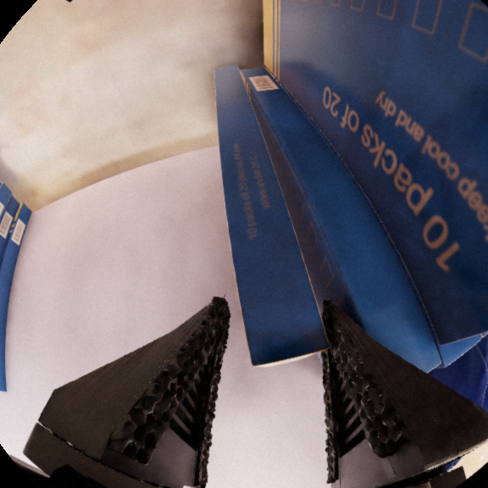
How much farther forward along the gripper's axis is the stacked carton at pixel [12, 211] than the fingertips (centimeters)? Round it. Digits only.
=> 11
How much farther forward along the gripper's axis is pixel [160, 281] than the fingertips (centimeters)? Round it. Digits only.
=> 7
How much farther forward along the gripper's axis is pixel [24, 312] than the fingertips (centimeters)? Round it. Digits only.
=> 2
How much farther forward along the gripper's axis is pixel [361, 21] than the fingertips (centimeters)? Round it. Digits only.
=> 2
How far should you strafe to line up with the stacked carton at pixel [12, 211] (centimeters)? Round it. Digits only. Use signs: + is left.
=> 40
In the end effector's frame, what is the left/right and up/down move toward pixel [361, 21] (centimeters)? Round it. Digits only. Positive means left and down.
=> [-3, -12]
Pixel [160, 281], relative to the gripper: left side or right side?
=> left
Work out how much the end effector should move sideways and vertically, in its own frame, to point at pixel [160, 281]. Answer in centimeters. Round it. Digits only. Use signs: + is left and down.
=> [10, 4]
